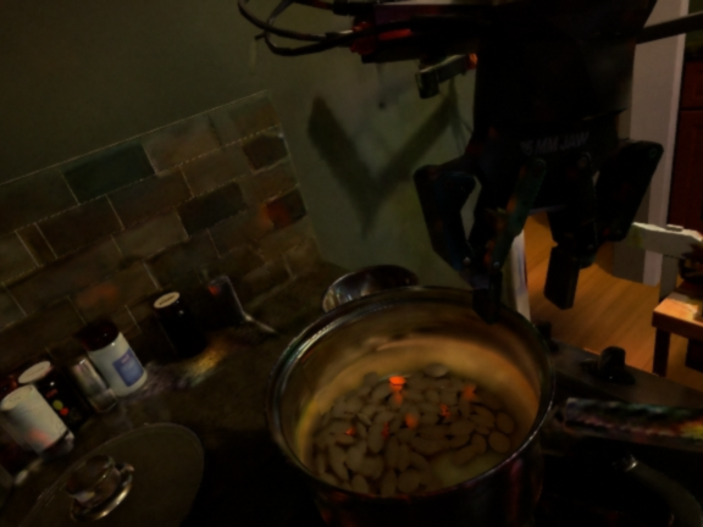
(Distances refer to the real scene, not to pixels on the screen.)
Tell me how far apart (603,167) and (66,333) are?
2.014 ft

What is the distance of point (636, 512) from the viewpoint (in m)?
0.314

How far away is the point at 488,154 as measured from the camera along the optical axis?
22.7 cm

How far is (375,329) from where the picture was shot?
0.367m

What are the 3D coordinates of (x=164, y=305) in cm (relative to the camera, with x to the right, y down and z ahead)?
(-25.2, 5.7, 57.1)

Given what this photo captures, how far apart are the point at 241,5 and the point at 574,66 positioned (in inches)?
7.72

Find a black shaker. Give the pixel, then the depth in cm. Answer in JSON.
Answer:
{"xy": [184, 327], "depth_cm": 58.6}

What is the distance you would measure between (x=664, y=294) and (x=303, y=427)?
0.666 meters

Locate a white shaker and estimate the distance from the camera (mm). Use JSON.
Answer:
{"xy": [50, 432], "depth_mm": 482}

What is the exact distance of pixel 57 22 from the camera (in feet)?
1.566

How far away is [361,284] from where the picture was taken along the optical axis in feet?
1.958

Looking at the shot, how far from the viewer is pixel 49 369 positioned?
504mm

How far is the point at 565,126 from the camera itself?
23.0 cm

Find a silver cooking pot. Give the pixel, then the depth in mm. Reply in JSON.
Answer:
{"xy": [524, 390], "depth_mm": 310}

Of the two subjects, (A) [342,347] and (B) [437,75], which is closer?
(A) [342,347]

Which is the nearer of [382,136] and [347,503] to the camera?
[347,503]

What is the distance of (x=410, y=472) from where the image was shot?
305mm

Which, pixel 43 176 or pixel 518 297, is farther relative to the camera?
pixel 518 297

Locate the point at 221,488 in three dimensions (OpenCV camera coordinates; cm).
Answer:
(-12.5, 21.6, 41.0)

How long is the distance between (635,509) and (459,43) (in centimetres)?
34.3
